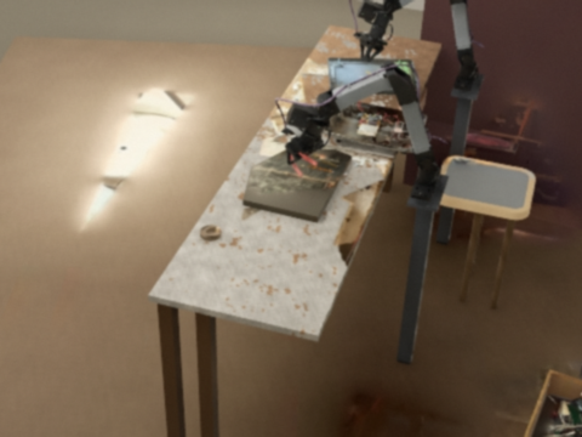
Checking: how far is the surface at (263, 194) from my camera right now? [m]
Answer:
3.08 m
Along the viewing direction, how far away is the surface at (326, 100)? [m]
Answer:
2.90 m
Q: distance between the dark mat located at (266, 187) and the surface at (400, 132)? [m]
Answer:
0.60 m
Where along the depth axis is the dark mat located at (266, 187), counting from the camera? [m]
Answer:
3.11 m
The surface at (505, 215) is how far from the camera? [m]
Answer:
3.57 m
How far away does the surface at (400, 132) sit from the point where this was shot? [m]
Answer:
3.40 m
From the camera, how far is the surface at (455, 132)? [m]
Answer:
3.88 m
